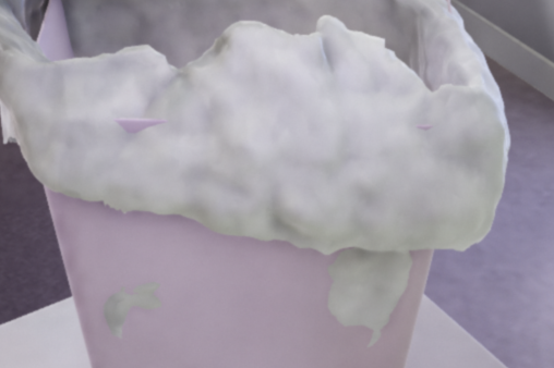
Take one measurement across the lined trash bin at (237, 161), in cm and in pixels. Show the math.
Actual span ≈ 24.1 cm
Edge pixels: (50, 209), (502, 190)
Span in the image = √((502 - 50)² + (209 - 190)²) = 452 px
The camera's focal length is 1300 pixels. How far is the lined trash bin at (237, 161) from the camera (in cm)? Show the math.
Depth = focal length · actual span / span in the image = 1300 · 24.1 / 452 = 69.3 cm
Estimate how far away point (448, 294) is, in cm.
203.7
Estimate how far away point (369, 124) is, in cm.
65.6
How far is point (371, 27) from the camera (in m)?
0.786
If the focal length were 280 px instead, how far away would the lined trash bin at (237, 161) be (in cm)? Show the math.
Depth = focal length · actual span / span in the image = 280 · 24.1 / 452 = 14.9 cm
